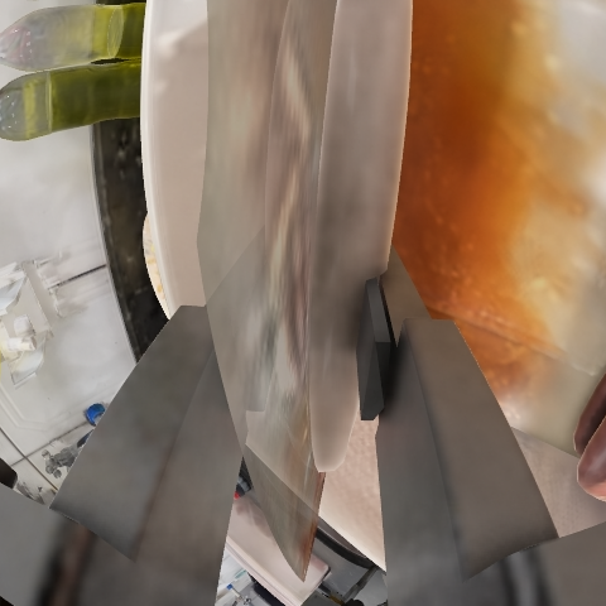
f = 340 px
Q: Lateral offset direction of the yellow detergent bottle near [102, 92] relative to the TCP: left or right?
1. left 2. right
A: 1. left
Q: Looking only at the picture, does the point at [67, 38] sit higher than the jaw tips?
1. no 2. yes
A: 2. yes
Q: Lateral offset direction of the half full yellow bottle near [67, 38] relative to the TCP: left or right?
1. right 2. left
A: 2. left
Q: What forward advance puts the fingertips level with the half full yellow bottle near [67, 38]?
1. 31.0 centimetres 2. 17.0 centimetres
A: 2. 17.0 centimetres
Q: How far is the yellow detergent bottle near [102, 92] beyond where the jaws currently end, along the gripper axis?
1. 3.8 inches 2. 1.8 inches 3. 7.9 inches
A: 3. 7.9 inches
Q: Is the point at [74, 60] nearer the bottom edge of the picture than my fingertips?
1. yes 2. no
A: 2. no
